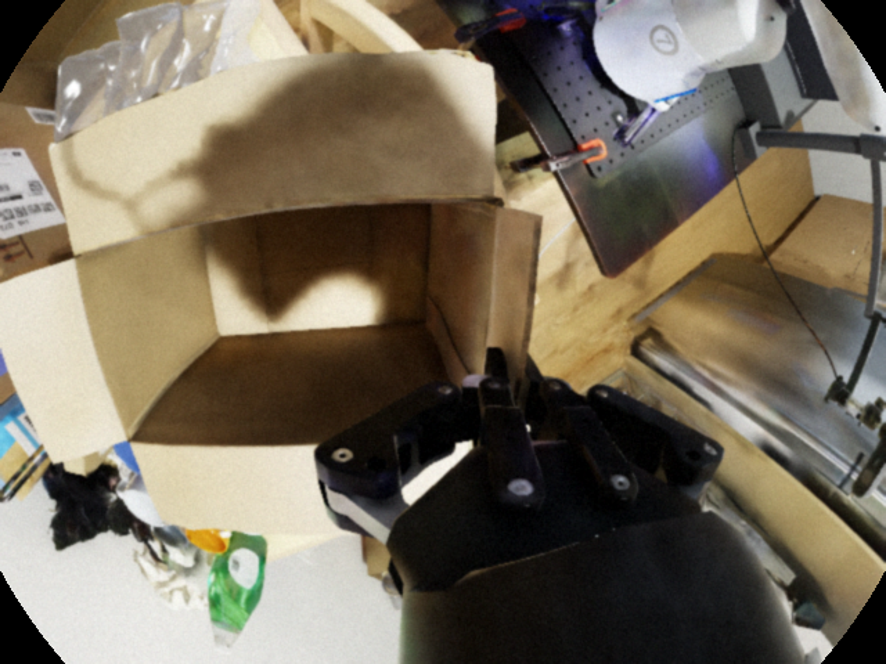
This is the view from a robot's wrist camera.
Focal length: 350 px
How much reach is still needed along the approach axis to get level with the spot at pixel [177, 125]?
0.7 centimetres
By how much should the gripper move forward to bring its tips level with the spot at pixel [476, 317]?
7.7 centimetres
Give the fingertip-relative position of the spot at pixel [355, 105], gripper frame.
Left 7.7 centimetres, then up 13.5 centimetres, then forward 2.9 centimetres
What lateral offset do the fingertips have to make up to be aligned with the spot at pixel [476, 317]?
Left 0.7 centimetres
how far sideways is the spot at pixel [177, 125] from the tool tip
Left 18.2 centimetres
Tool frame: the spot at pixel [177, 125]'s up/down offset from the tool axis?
Up 14.1 centimetres
